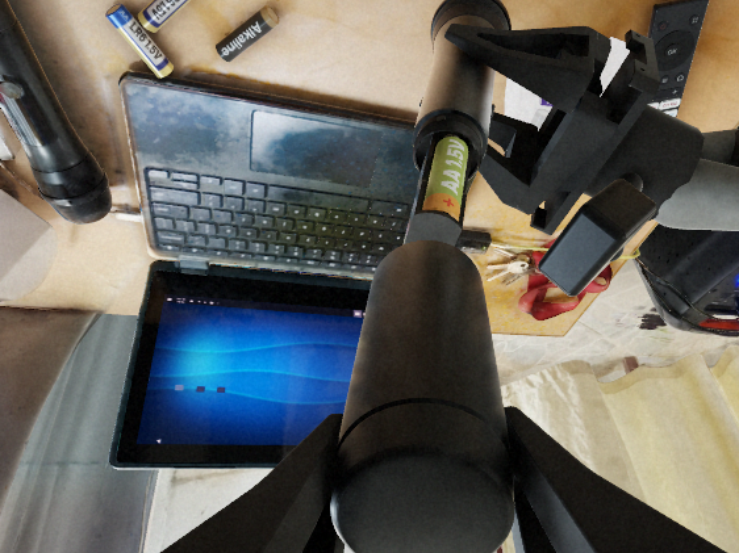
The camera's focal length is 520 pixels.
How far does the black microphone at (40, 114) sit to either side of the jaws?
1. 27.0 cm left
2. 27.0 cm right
1
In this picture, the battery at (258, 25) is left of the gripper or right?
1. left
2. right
1
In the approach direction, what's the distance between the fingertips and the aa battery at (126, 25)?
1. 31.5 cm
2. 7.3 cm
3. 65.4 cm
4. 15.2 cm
1
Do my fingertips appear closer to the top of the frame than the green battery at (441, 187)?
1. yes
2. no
2
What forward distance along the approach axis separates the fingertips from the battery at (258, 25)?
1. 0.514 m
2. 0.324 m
2
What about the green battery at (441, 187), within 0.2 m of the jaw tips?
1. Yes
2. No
1
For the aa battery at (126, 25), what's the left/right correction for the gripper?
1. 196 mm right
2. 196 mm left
2
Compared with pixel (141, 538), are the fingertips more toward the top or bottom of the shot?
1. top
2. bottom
1
